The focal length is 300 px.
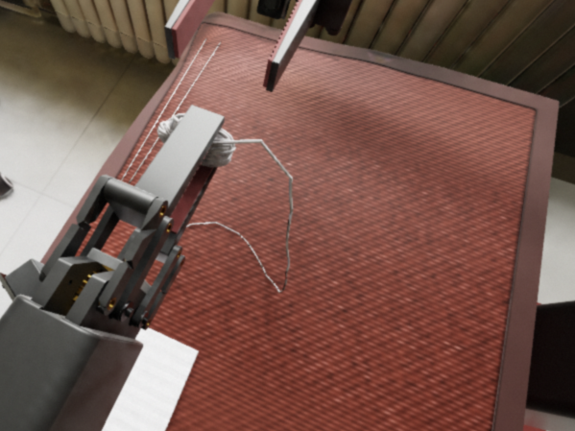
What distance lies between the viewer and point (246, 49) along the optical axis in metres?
0.567

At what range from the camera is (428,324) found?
0.436 metres

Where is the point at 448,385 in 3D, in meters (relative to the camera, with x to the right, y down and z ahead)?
(0.181, 0.209, 0.411)

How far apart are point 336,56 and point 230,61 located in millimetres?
185

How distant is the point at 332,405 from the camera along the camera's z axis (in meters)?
0.365

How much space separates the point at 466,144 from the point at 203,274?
454mm

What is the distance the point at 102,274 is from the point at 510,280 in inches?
20.66

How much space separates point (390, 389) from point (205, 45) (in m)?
0.603

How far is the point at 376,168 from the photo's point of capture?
0.520 meters

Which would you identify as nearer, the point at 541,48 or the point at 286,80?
the point at 286,80

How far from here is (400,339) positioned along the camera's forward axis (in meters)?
0.420

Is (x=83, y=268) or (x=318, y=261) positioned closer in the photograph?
(x=83, y=268)

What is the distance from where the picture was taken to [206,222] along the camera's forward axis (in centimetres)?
41.9

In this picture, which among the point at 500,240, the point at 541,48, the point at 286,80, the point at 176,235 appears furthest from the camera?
the point at 541,48

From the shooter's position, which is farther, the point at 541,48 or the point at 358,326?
the point at 541,48

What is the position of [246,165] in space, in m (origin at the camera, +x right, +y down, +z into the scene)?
(-0.073, -0.073, 0.471)

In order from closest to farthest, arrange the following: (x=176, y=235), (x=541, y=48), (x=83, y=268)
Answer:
(x=83, y=268), (x=176, y=235), (x=541, y=48)

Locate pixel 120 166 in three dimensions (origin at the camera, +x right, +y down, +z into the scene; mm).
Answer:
(-260, -75, 420)

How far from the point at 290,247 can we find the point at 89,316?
1.118 ft

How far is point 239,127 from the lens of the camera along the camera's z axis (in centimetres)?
49.7

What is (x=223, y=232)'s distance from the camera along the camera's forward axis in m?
0.419

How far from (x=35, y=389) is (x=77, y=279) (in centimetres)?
4.5

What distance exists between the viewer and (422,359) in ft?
1.365
